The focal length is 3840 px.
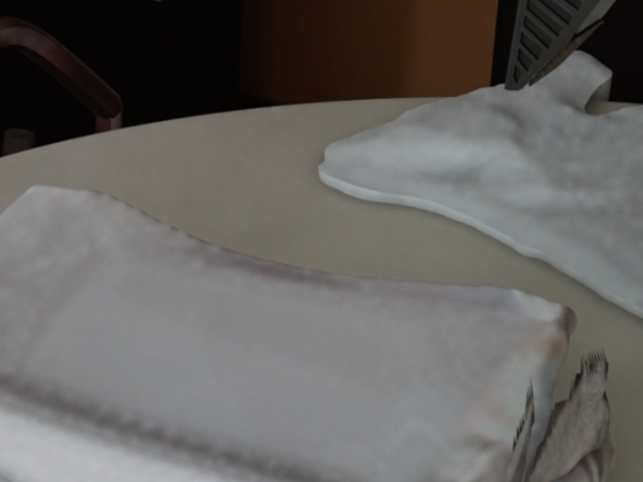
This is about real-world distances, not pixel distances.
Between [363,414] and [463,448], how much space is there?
3.8 centimetres

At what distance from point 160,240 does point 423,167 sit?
27.0 centimetres

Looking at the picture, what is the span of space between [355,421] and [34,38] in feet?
3.391

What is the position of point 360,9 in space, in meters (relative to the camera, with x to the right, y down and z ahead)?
(0.030, -0.182, 3.026)

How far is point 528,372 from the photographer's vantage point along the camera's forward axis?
1257 mm

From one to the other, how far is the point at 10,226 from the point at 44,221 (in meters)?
0.013

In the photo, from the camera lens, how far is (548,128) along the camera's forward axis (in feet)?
5.268

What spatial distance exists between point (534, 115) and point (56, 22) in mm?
964

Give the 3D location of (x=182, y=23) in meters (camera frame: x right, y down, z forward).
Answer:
(-0.096, -0.151, 2.665)

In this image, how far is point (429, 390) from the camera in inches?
48.60

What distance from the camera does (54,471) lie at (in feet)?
3.807

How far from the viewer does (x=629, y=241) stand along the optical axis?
59.98 inches

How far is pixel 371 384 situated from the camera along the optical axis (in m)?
1.235

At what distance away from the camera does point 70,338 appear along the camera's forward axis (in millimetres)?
1243

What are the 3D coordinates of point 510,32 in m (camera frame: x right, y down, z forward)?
(0.095, -0.105, 1.934)

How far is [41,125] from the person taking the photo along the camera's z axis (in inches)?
100.80

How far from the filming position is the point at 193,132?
1.605m
